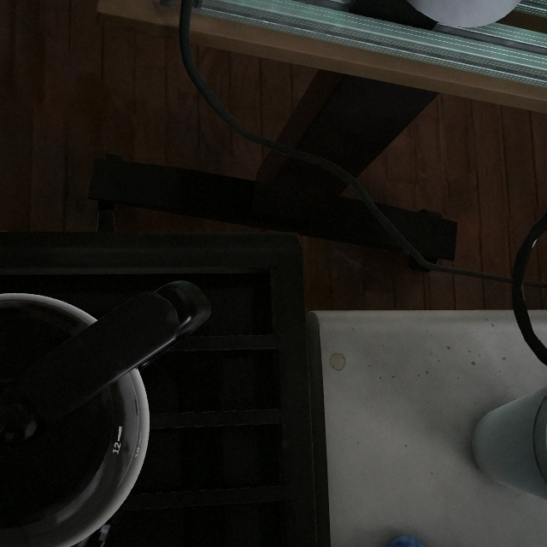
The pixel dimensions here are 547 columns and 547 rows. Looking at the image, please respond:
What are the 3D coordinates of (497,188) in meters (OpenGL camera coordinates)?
(0.420, 0.160, -1.737)

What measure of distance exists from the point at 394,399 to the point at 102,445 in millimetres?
278

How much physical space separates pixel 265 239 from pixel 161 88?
3.565ft

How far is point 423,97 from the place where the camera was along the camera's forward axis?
0.974 meters

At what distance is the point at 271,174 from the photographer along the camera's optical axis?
1340mm

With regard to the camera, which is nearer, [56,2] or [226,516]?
[226,516]

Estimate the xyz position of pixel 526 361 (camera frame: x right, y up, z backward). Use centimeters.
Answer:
(19.4, -6.8, -70.9)

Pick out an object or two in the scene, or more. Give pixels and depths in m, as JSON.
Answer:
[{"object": "pale teal cup", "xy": [505, 431], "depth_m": 0.612}, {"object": "stove grates", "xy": [32, 255], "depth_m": 0.615}]

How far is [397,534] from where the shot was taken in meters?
0.663

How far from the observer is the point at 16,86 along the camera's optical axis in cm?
163.3

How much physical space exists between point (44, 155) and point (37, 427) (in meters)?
1.219

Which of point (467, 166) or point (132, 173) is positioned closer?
point (132, 173)

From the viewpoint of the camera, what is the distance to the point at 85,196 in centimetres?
161.6

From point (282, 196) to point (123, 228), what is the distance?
0.361 metres

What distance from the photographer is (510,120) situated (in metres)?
1.769

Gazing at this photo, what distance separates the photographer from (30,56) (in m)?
1.648

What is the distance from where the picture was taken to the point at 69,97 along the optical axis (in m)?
1.646

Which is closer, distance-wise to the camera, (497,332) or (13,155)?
(497,332)
